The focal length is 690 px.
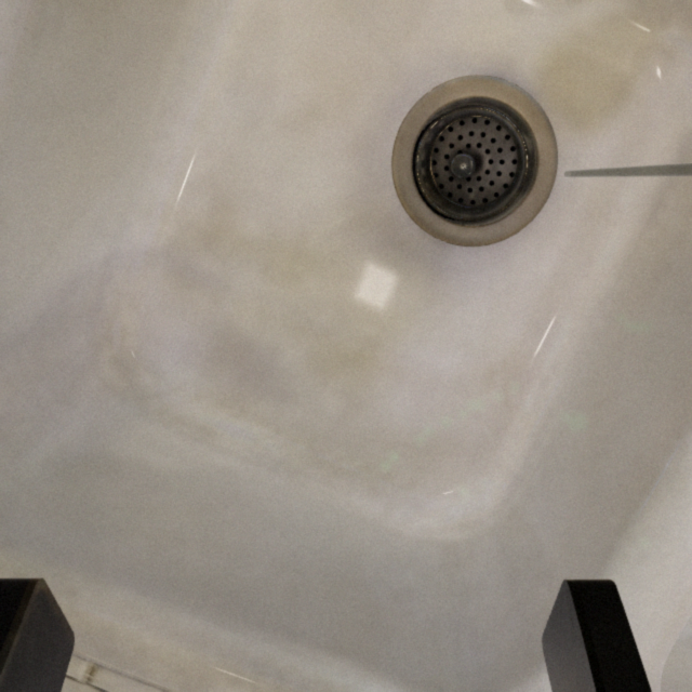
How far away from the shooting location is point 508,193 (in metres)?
0.52

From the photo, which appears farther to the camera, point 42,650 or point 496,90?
point 496,90

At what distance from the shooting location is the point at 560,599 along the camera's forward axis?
4.38 inches

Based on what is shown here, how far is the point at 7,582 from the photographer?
107mm

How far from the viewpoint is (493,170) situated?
52.1 centimetres

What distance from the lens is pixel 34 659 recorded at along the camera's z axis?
0.349 ft

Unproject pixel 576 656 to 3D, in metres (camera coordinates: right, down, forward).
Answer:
(0.034, 0.046, 0.104)

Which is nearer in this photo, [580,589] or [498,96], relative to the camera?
[580,589]

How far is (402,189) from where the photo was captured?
48.5cm

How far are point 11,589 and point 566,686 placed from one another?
0.09m

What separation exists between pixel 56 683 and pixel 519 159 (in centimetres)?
47.7

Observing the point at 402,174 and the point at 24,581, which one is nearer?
the point at 24,581

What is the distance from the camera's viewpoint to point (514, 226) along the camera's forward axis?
491mm

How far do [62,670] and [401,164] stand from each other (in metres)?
0.42

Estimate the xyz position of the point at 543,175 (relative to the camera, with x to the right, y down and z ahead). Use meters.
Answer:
(0.138, -0.119, 0.484)

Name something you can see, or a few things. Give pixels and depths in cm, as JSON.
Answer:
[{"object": "sink drain strainer", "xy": [470, 163], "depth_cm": 51.1}]

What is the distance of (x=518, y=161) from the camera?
514 mm
